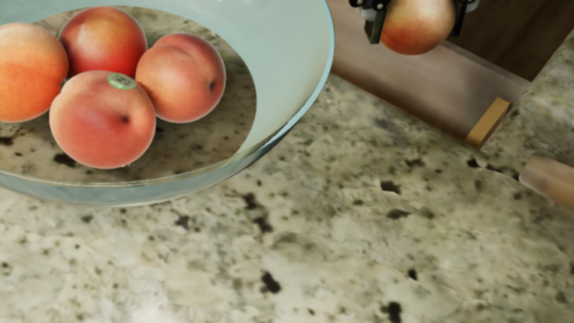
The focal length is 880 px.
Tell me how far it is between the red fruit located at [102, 106] and the wooden-handled utensil located at [539, 175]. [centimeters] Just the number.
29.6

Tell me how far it is between the surface at [237, 321] and the surface at [521, 318]. [centimeters] Just the number.
18.4

Tell me how far it is between the surface at [487, 234] and the surface at [430, 7]. [centimeters] Just the number.
20.8

